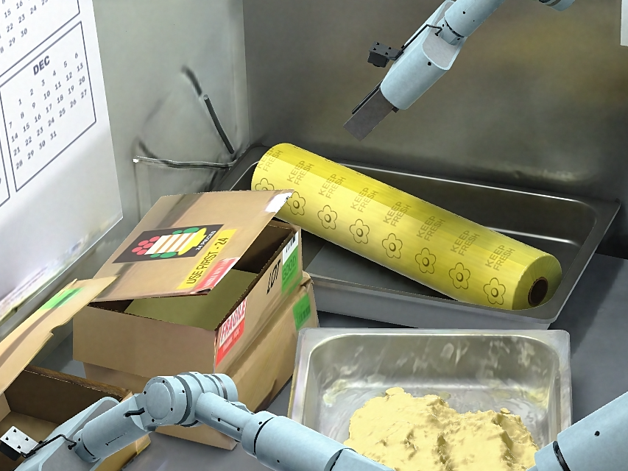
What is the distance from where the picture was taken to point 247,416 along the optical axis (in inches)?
102.24

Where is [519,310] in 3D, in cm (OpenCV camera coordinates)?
(25.6, 9.3, 320.3)

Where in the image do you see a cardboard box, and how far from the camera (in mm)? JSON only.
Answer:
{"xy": [244, 268], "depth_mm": 3254}

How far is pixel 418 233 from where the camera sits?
3.322m

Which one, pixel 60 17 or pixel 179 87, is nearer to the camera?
pixel 60 17

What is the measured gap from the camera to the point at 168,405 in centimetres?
262.2

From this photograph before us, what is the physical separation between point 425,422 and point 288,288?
280 millimetres

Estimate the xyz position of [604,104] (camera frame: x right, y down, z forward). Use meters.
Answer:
(0.381, -0.171, 3.373)

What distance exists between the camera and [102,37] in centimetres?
323.8

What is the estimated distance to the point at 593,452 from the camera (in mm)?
2400

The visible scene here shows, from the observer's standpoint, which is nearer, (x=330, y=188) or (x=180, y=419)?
(x=180, y=419)

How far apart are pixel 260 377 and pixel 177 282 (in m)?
0.188

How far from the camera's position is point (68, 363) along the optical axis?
10.636ft

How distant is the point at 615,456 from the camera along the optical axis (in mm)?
2395

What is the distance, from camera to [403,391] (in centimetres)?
313.4

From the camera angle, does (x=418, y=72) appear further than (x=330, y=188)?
No

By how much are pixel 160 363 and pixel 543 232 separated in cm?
67.6

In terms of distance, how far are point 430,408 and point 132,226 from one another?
1.851 ft
